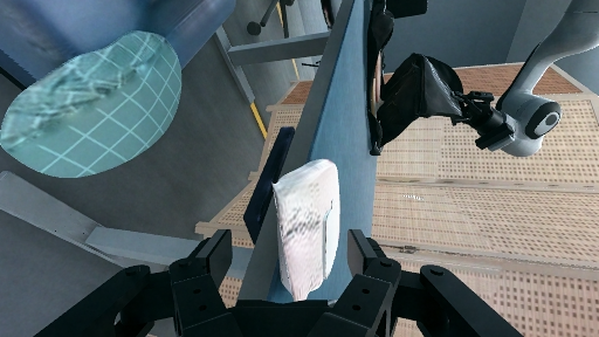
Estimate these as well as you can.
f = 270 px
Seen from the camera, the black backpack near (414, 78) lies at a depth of 75.4 centimeters.
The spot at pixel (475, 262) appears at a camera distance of 82.3 centimeters.
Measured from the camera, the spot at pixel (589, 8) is 63.7 centimeters away.
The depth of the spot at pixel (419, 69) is 78.3 centimeters.
